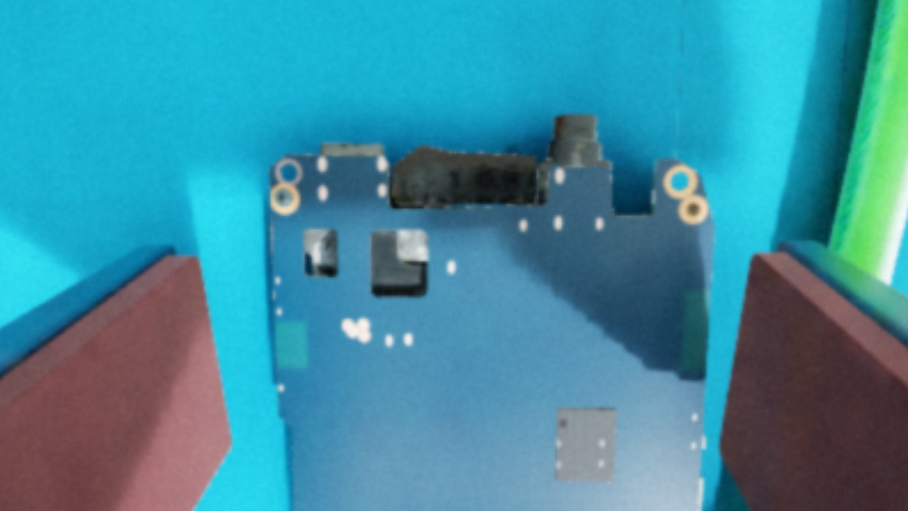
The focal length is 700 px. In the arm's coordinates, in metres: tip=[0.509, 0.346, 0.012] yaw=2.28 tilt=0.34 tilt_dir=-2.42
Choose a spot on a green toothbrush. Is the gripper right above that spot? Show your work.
Green toothbrush: pixel (883, 129)
Where the gripper would land: (472, 343)
Gap right in the picture: about 0.046 m
Gap up in the picture: about 0.025 m
Picture right, in the arm's axes = (cos(yaw), sin(yaw)) = (cos(2.28), sin(2.28)) = (-0.651, 0.759)
Picture up, in the arm's axes = (-sin(yaw), cos(yaw)) = (-0.759, -0.651)
Move = gap right * picture right + gap up * picture up = 0.046 * (-0.651, 0.759) + 0.025 * (-0.759, -0.651) = (-0.049, 0.019) m
Target = tip + move = (0.509, 0.346) + (-0.049, 0.019) = (0.460, 0.365) m
Length of the move = sqrt((-0.049)^2 + 0.019^2) = 0.053 m
Lined up (within 0.02 m)? 0.053 >= 0.02, so no
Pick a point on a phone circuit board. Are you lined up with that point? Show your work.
Phone circuit board: pixel (455, 452)
Where the gripper would land: (472, 343)
Gap right in the picture: about -0.002 m
Gap up in the picture: about -0.015 m
Picture right, in the arm's axes = (cos(yaw), sin(yaw)) = (cos(2.28), sin(2.28)) = (-0.651, 0.759)
Picture up, in the arm's axes = (-sin(yaw), cos(yaw)) = (-0.759, -0.651)
Move = gap right * picture right + gap up * picture up = -0.002 * (-0.651, 0.759) + (-0.015) * (-0.759, -0.651) = (0.013, 0.008) m
Target = tip + move = (0.509, 0.346) + (0.013, 0.008) = (0.522, 0.354) m
Length of the move = sqrt(0.013^2 + 0.008^2) = 0.015 m
Lined up (within 0.02 m)? 0.015 < 0.02, so yes
